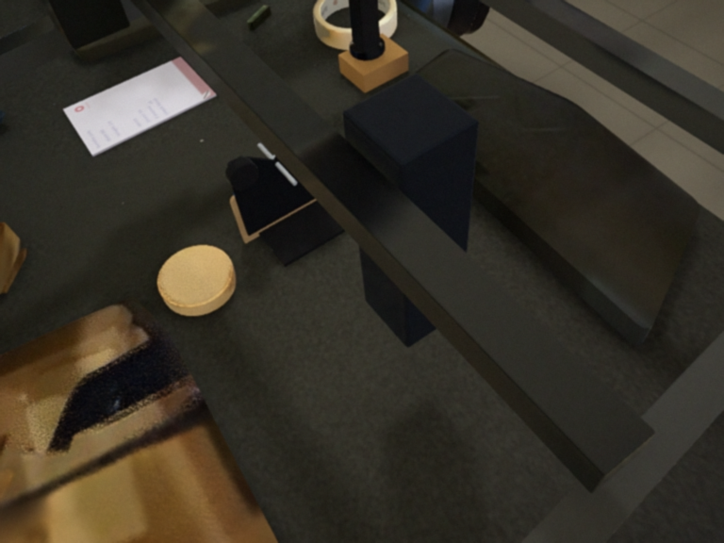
Quick one: depth of the round tan disc near (x=204, y=270)?
=> 53.3 cm
Quick one: depth of the wooden block near (x=349, y=65)?
=> 66.7 cm
Quick one: depth of the white notepad near (x=99, y=123)?
=> 66.8 cm
Quick one: depth of point (x=600, y=263)?
=> 49.6 cm
